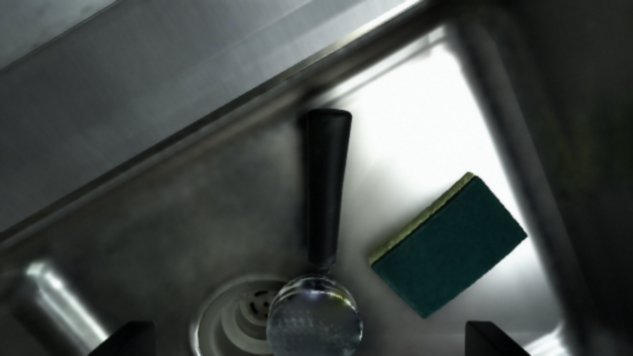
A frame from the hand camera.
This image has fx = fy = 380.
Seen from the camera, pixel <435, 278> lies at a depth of 12.0 inches.
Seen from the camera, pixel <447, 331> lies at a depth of 13.5 inches.
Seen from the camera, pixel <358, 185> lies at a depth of 11.8 inches.
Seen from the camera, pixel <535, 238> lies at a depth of 12.7 inches.
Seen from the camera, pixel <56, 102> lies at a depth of 5.7 inches.
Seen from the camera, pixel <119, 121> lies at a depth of 5.9 inches.
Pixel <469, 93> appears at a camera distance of 11.3 inches.
